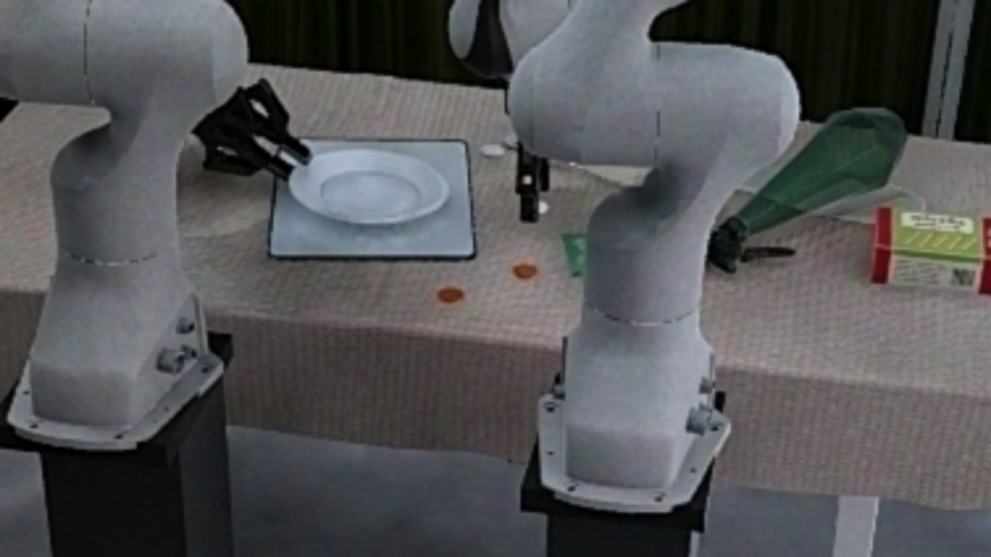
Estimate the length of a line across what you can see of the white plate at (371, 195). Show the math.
Actual span ≈ 18.2 cm
Opposite edges: (289, 186), (449, 186)
Span in the image = 449 − 289 = 160 px
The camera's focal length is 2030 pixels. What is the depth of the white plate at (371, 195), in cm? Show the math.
Distance = focal length × actual span ÷ span in the image = 2030 × 18.2 ÷ 160 = 230.9 cm
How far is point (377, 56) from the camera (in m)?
2.847
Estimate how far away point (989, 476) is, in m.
2.143
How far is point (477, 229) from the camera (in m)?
2.312
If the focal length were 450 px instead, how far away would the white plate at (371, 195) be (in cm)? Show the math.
Distance = focal length × actual span ÷ span in the image = 450 × 18.2 ÷ 160 = 51.2 cm
